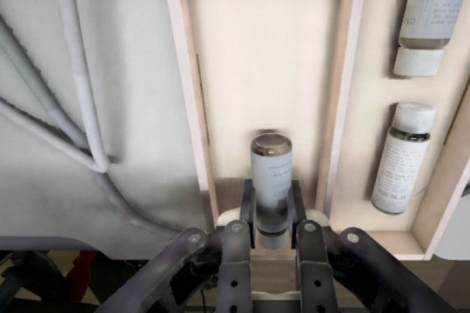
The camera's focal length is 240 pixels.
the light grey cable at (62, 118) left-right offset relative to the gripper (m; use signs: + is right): -0.143
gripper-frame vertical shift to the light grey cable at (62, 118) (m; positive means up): 0.039
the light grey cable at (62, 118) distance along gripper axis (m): 0.030
